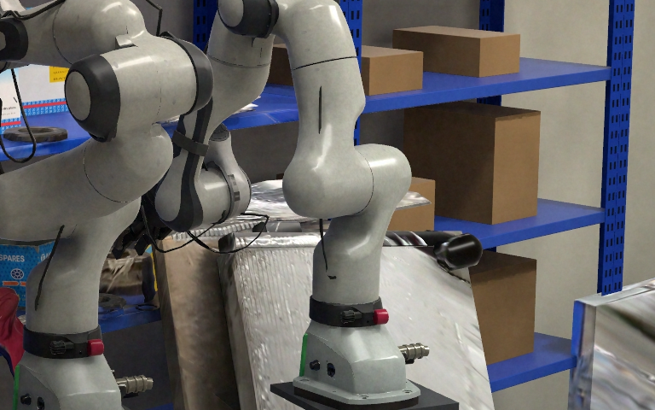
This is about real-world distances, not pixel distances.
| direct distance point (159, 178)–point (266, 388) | 1.09 meters |
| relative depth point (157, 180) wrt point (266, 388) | -1.01 meters |
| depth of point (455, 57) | 4.98 meters |
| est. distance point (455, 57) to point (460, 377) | 0.92 meters |
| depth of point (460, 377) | 4.37 meters |
